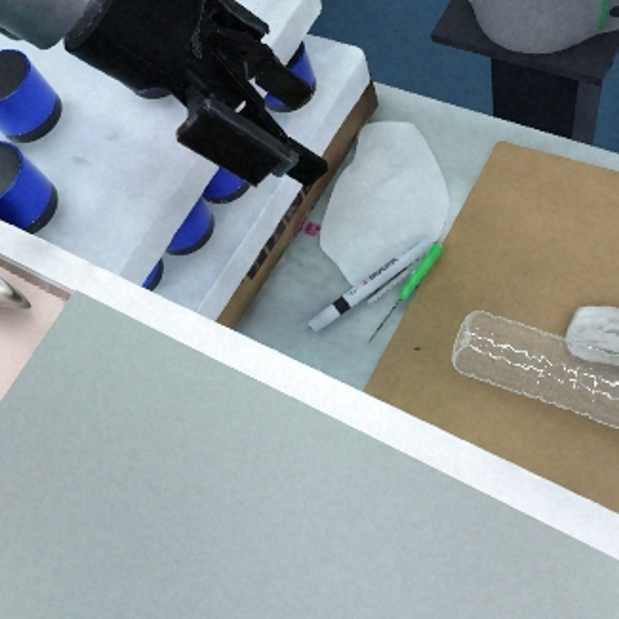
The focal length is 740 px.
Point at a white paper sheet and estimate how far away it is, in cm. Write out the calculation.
Position in the image: (385, 160)
Edges: (321, 227), (437, 162)
Apparent size = √((437 - 321)² + (227 - 162)²) = 133 px
Actual size ≈ 13.9 cm
Depth = focal length · actual size / apparent size = 740 · 13.9 / 133 = 77.3 cm
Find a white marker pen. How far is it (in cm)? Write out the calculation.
Position in the image: (408, 254)
Edges: (337, 308), (430, 239)
Apparent size = √((430 - 337)² + (308 - 239)²) = 116 px
Actual size ≈ 11.4 cm
Depth = focal length · actual size / apparent size = 740 · 11.4 / 116 = 72.7 cm
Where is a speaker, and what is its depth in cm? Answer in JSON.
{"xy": [23, 99], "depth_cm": 59.9}
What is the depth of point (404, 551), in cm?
19.2
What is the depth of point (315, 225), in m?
0.778
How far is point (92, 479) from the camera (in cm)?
21.9
